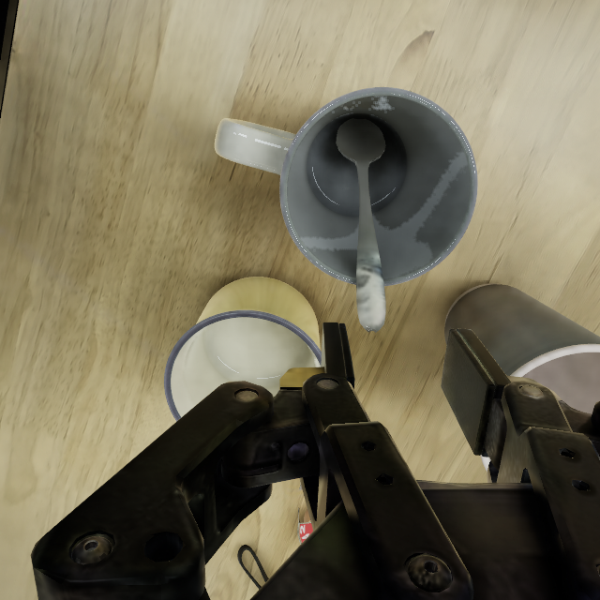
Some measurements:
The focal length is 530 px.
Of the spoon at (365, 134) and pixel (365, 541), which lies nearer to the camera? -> pixel (365, 541)
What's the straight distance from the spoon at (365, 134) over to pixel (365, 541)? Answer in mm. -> 278
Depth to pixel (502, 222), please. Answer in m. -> 0.358
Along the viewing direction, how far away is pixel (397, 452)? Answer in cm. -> 9.3
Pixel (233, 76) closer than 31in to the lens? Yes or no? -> Yes
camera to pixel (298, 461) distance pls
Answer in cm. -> 12.1
